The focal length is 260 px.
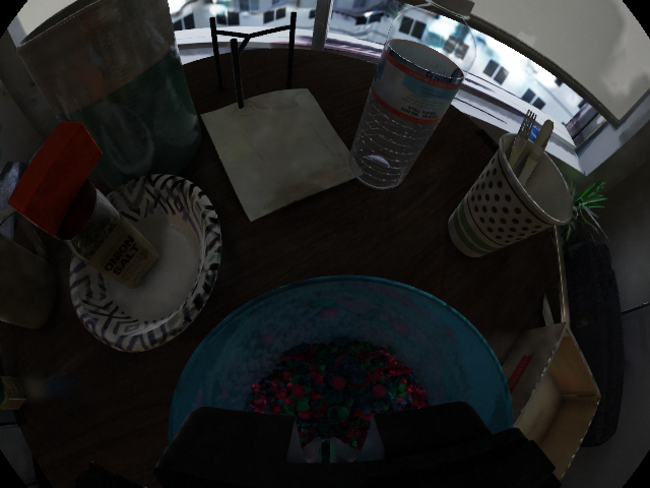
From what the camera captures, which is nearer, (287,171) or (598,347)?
(287,171)

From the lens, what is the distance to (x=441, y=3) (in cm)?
10.1

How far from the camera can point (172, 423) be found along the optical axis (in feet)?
0.30

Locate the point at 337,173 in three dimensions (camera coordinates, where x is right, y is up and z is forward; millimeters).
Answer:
(13, 71, 260)

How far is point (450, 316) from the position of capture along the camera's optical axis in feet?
0.40

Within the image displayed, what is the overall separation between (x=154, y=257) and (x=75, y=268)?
3.10 inches

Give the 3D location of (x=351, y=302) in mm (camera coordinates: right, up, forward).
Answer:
(14, -31, 139)

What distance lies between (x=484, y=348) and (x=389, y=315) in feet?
0.19

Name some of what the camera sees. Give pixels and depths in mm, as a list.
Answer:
- water bottle (411, 61): 134 mm
- blue bowl (284, 318): 138 mm

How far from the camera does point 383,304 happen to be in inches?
5.40

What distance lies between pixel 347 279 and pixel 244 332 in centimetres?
6.0

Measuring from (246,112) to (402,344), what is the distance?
26.0 centimetres

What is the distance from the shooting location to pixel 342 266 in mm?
229

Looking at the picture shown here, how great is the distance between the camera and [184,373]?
10.4 cm

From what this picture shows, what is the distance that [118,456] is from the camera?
128mm

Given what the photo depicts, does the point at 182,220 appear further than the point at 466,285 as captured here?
No

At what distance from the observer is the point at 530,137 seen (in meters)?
0.70
